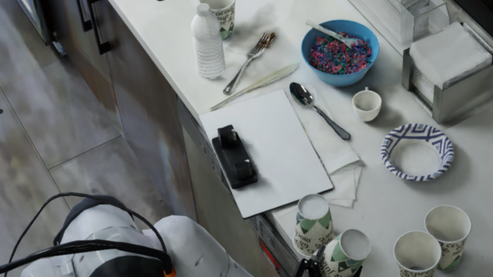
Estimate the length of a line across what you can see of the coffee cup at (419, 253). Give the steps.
Actual span ≈ 8.8 cm
Edges: (393, 253), (441, 253)
Span in the image = 441 − 393 = 48 px
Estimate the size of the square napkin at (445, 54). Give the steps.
Actual span ≈ 13.6 cm
Edges: (420, 70), (472, 37)
Span in the image = √((472 − 420)² + (70 − 37)²) = 62 px
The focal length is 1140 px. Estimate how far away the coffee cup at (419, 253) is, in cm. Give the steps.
Distance from the camera = focal length × actual span ÷ span in the image = 1140 × 8.8 ÷ 48 = 209.0 cm
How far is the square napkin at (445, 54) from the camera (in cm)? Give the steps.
Distance from the camera = focal length × actual span ÷ span in the image = 1140 × 13.6 ÷ 62 = 250.1 cm
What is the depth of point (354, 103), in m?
2.47
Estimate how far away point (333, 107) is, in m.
2.52
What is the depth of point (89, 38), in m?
3.32
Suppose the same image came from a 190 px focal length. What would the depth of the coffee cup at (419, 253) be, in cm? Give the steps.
Distance from the camera = focal length × actual span ÷ span in the image = 190 × 8.8 ÷ 48 = 34.8 cm
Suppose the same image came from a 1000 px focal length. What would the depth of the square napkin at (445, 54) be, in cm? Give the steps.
Distance from the camera = focal length × actual span ÷ span in the image = 1000 × 13.6 ÷ 62 = 219.4 cm
